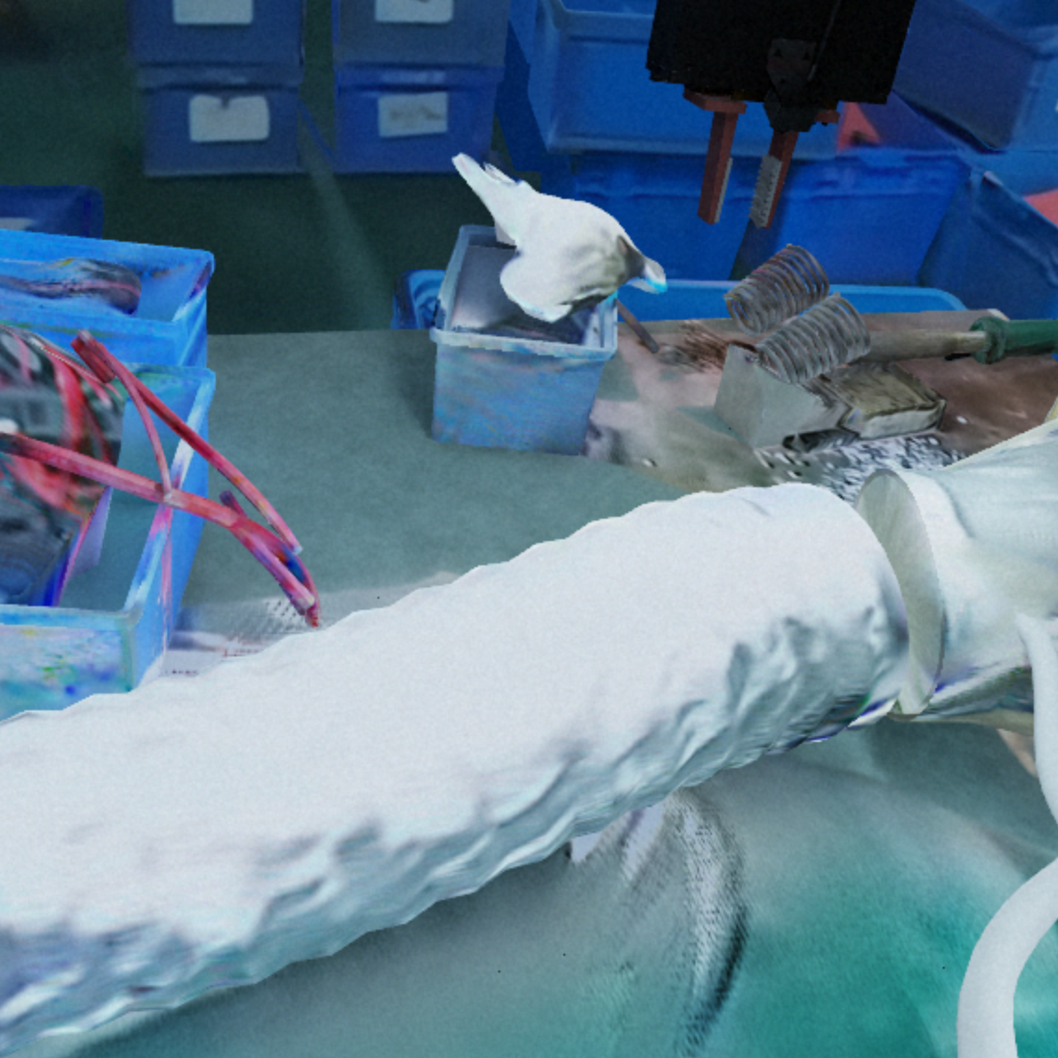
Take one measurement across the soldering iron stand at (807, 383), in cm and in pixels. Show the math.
Real size ≈ 9.3 cm
Edge pixels: (745, 441), (866, 329)
Size in the image = √((866 - 745)² + (441 - 329)²) = 165 px
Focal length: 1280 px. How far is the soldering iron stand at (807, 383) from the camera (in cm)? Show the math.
Depth = focal length · real size / size in the image = 1280 · 9.3 / 165 = 72.1 cm
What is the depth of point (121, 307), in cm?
63.0
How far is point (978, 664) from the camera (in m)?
0.473
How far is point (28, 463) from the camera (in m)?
0.521
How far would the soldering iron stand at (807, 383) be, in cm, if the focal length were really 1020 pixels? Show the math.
Depth = focal length · real size / size in the image = 1020 · 9.3 / 165 = 57.5 cm
